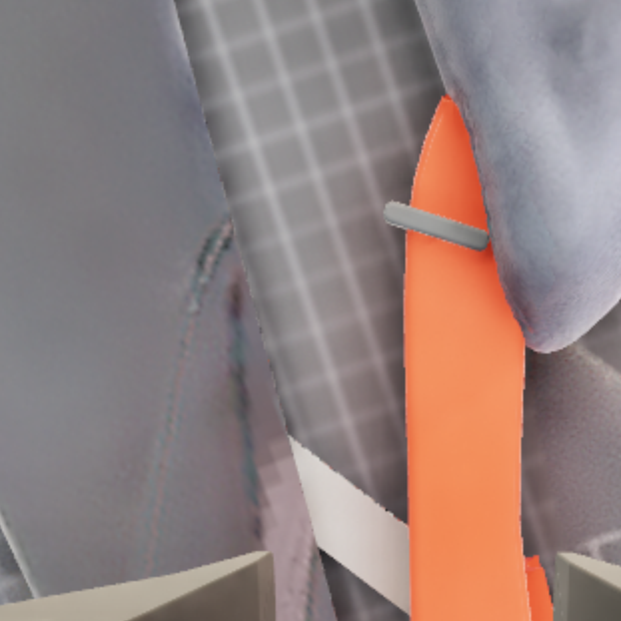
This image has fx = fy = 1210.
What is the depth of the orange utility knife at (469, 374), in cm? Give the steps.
Real size ≈ 2.2 cm
Opposite edges: (405, 379), (524, 371)
Apparent size = √((524 − 405)² + (379 − 371)²) = 119 px
Distance from the camera = focal length × real size / apparent size = 1210 × 2.2 / 119 = 22.4 cm
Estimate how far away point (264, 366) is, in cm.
24.0
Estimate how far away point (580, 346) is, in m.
0.244
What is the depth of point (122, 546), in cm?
24.2
